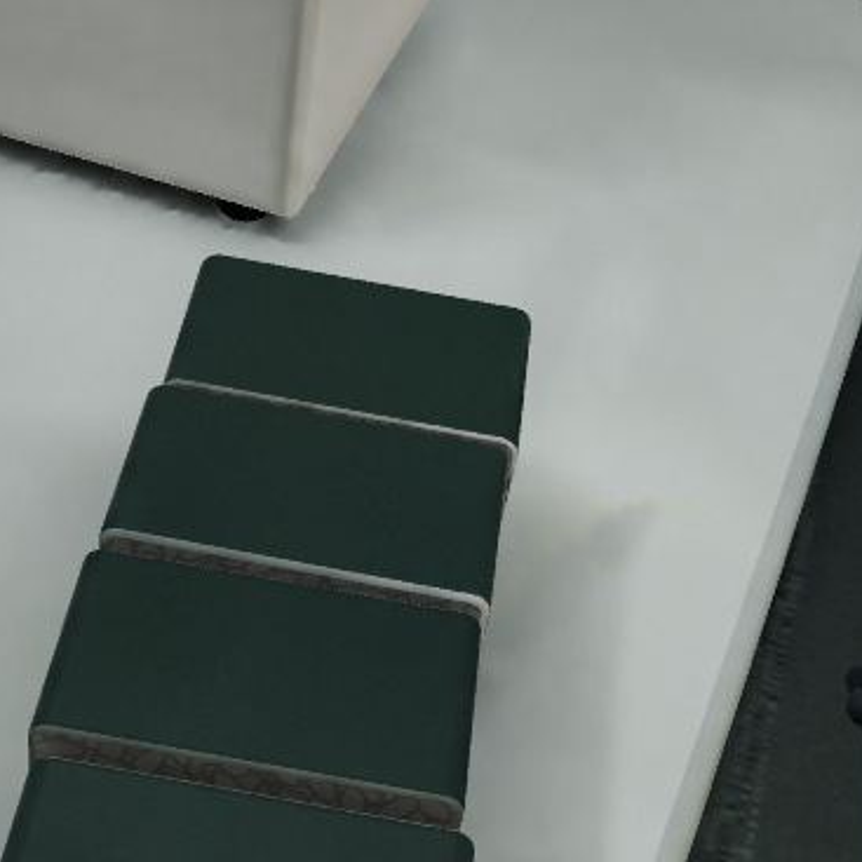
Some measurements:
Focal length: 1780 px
In the end effector's frame, what displacement reaches the spot at pixel <355, 214>?
right 0.010 m, up 0.011 m, forward 0.179 m
